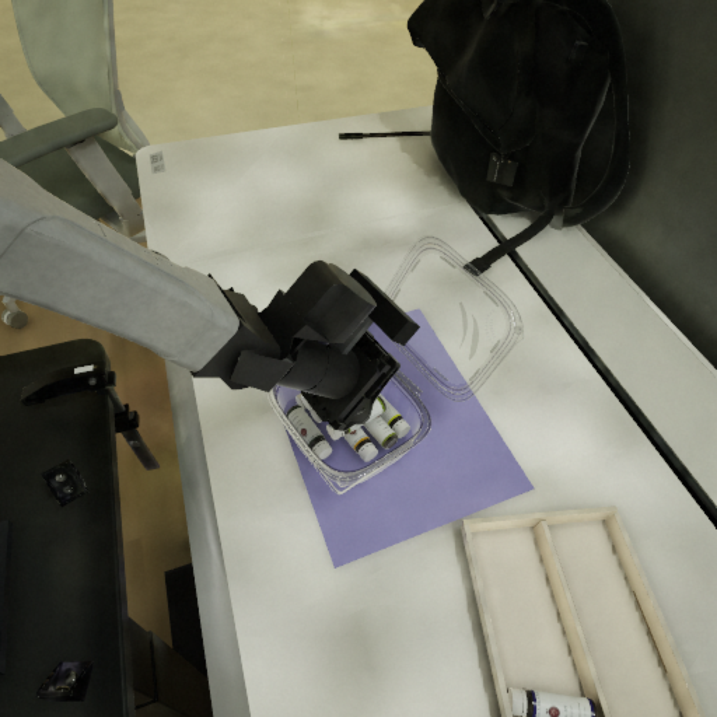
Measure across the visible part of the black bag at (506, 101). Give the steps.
Real span ≈ 50.7 cm
Edges: (413, 13), (612, 202)
Apparent span = √((612 − 413)² + (202 − 13)²) = 274 px
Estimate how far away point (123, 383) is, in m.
1.623
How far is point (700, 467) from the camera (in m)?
0.678
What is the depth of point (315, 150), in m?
1.127
